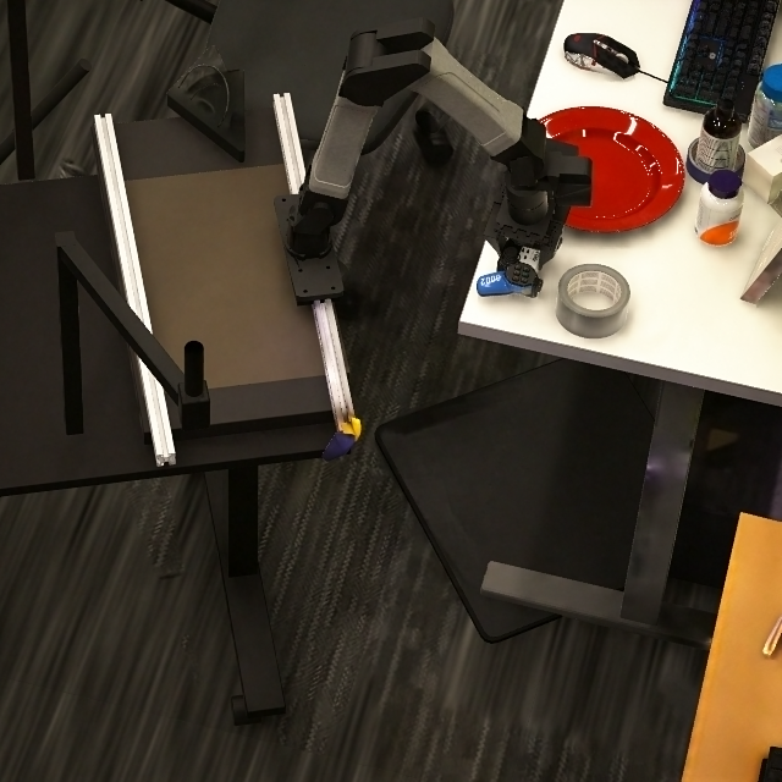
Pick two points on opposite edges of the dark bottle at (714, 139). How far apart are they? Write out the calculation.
Actual size ≈ 6.0 cm
Edges: (699, 137), (739, 144)
Size in pixels = √((739 − 699)² + (144 − 137)²) = 41 px
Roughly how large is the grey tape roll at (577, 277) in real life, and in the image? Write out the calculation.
Actual size ≈ 11.2 cm
Edges: (587, 338), (598, 264)
Size in pixels = √((598 − 587)² + (338 − 264)²) = 75 px
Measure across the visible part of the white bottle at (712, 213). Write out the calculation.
Actual size ≈ 6.3 cm
Edges: (697, 211), (740, 218)
Size in pixels = √((740 − 697)² + (218 − 211)²) = 44 px
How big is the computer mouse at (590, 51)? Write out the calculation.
Actual size ≈ 12.0 cm
Edges: (563, 45), (638, 62)
Size in pixels = √((638 − 563)² + (62 − 45)²) = 77 px
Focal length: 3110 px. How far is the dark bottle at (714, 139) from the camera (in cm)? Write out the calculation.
Distance = focal length × actual size ÷ size in pixels = 3110 × 6.0 ÷ 41 = 455.1 cm
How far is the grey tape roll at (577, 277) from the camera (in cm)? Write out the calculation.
Distance = focal length × actual size ÷ size in pixels = 3110 × 11.2 ÷ 75 = 464.4 cm
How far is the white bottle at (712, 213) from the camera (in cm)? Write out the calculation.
Distance = focal length × actual size ÷ size in pixels = 3110 × 6.3 ÷ 44 = 445.3 cm
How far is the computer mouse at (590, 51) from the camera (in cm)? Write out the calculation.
Distance = focal length × actual size ÷ size in pixels = 3110 × 12.0 ÷ 77 = 484.7 cm
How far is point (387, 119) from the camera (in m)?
5.144
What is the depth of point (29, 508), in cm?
511.5
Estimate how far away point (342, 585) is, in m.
5.046
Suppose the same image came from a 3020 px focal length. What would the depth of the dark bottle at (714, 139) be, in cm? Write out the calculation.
Distance = focal length × actual size ÷ size in pixels = 3020 × 6.0 ÷ 41 = 442.0 cm
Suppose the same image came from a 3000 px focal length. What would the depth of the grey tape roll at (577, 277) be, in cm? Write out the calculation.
Distance = focal length × actual size ÷ size in pixels = 3000 × 11.2 ÷ 75 = 448.0 cm
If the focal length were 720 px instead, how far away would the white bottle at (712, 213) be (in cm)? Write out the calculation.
Distance = focal length × actual size ÷ size in pixels = 720 × 6.3 ÷ 44 = 103.1 cm
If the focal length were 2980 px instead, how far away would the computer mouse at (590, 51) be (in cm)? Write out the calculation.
Distance = focal length × actual size ÷ size in pixels = 2980 × 12.0 ÷ 77 = 464.4 cm
